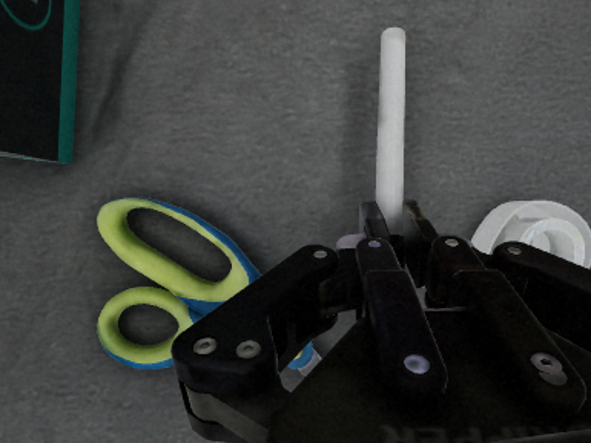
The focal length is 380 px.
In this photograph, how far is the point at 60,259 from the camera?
0.658ft

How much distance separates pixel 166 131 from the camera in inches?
7.84

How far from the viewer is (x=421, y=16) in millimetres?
196

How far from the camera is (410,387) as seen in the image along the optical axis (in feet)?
0.21

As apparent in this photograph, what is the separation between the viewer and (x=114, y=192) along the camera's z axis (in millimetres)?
200

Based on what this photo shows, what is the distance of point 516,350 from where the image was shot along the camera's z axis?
2.84 inches

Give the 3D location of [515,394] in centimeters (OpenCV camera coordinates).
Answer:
(4.3, 3.4, 6.8)

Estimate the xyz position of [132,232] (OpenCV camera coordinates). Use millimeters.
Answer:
(-80, 7, 201)

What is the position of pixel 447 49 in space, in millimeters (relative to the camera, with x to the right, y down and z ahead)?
(80, -87, 197)

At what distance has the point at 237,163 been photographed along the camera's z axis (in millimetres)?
200

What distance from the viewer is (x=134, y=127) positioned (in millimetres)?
198

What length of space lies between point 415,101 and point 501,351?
0.15 meters

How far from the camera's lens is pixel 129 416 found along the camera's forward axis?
0.20m

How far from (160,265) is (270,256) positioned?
0.177ft

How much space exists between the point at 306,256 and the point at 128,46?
0.15 meters
